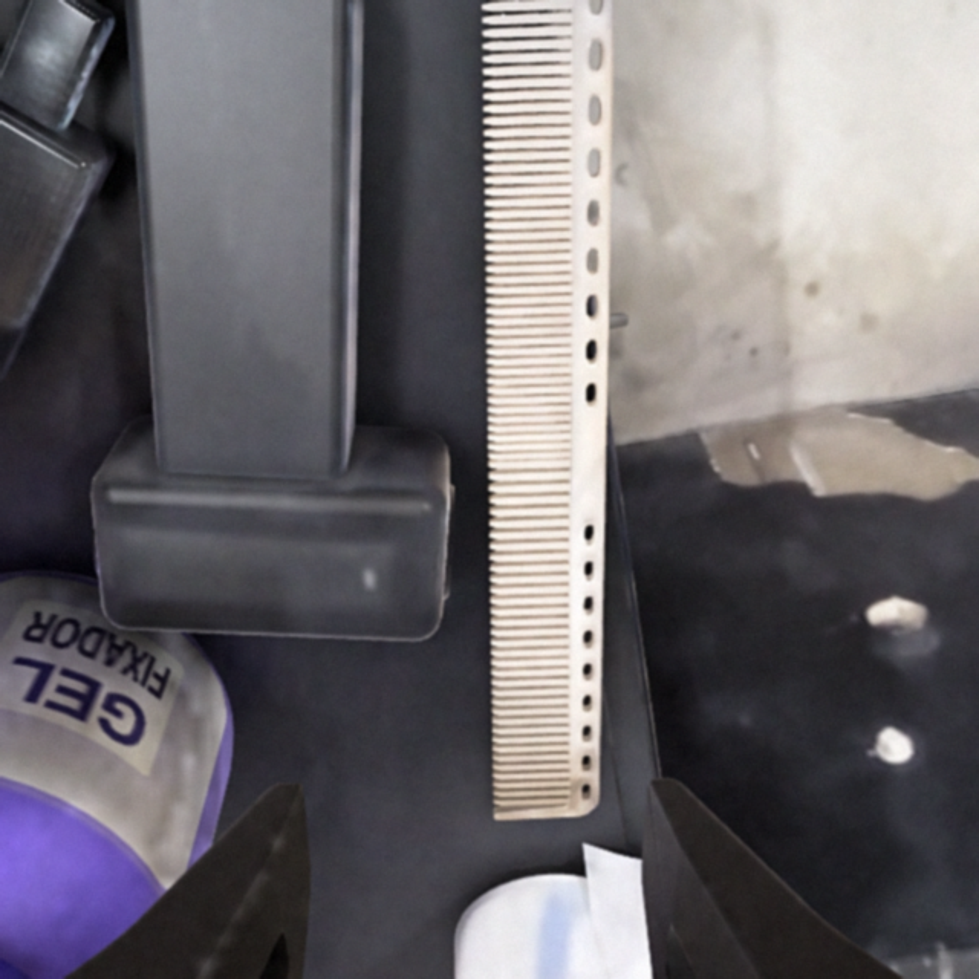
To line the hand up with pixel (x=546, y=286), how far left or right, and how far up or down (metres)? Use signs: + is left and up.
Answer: (-0.016, 0.020)
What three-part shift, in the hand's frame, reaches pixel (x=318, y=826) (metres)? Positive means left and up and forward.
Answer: (0.043, -0.135, 0.146)
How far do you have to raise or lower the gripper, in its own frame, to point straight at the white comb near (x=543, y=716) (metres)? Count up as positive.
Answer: -0.095
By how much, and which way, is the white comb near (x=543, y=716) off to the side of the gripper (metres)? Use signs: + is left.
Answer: -0.018
